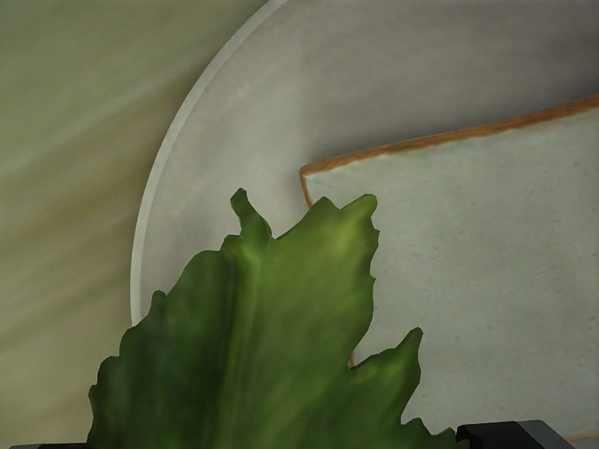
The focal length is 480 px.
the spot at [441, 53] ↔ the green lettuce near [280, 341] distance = 11.3cm.
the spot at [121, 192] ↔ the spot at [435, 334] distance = 11.2cm.
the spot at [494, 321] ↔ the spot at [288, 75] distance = 9.8cm.
